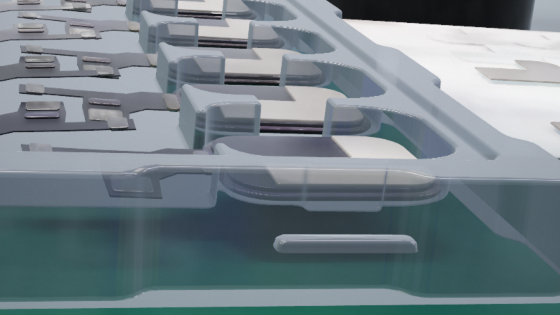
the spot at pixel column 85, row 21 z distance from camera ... 35.8 cm
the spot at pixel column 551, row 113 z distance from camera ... 34.2 cm
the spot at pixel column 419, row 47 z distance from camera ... 42.6 cm
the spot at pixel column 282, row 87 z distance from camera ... 29.4 cm
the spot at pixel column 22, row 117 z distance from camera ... 24.8 cm
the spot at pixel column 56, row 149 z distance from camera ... 22.5 cm
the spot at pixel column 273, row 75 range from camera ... 30.6 cm
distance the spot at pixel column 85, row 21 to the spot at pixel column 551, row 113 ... 14.7 cm
